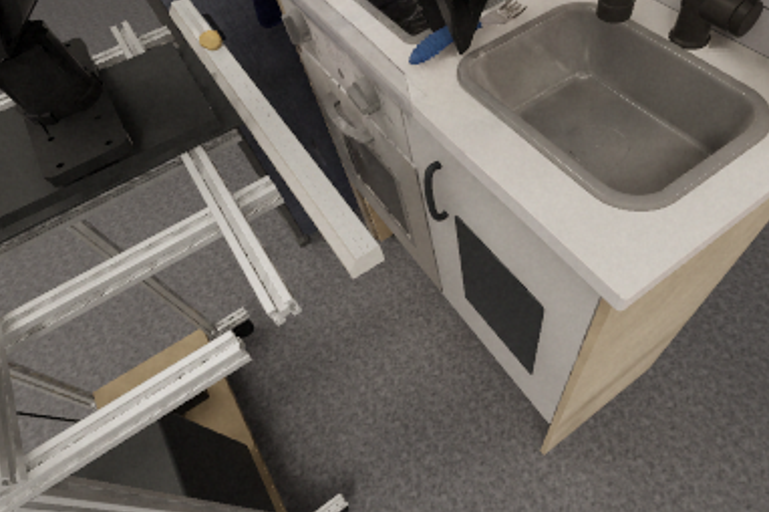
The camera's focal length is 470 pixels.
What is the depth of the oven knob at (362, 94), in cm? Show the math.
Real size ≈ 4.1 cm
Endpoints: (353, 80), (374, 112)
Size in the image = √((374 − 353)² + (112 − 80)²) = 38 px
Distance = focal length × real size ÷ size in the image = 470 × 4.1 ÷ 38 = 50.7 cm
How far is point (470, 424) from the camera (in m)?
0.896
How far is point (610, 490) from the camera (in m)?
0.817
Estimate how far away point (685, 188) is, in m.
0.344
